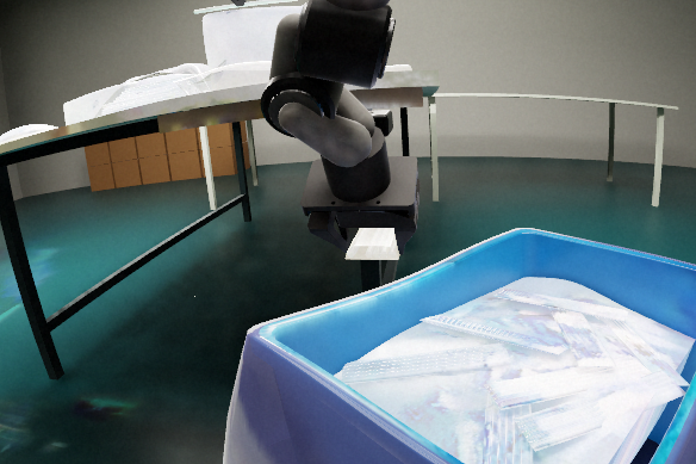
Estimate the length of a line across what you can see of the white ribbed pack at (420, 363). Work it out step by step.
True size ~ 22.0 cm
Edge pixels: (342, 374), (507, 353)
Size in pixels = sqrt((507 - 342)**2 + (374 - 353)**2) = 166 px
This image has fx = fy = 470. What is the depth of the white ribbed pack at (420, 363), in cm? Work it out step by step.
Depth = focal length * true size / size in pixels = 470 * 22.0 / 166 = 62.3 cm
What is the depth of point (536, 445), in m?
0.43
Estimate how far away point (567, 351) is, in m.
0.57
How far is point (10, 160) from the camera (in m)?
1.07
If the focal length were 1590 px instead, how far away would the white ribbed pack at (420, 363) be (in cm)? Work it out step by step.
Depth = focal length * true size / size in pixels = 1590 * 22.0 / 166 = 210.7 cm
